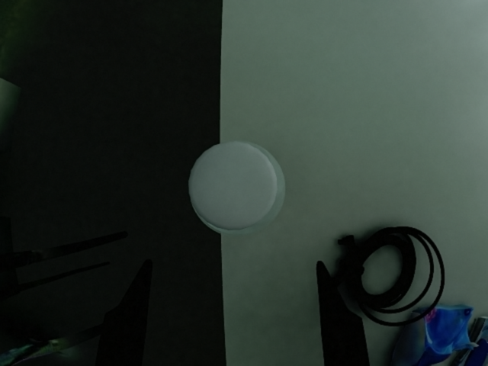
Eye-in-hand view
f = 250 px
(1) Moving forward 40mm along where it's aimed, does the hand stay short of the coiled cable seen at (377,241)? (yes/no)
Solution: yes
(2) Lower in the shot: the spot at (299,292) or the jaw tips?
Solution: the spot at (299,292)
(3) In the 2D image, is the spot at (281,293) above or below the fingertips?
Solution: below
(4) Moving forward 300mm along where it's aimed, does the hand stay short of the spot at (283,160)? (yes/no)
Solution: no
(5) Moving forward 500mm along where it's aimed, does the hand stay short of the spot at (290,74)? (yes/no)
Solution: no
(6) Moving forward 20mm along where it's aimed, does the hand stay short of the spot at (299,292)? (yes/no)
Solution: yes
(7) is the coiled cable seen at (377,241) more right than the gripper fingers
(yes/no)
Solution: yes
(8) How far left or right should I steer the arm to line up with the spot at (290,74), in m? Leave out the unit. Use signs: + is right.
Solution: +0.058
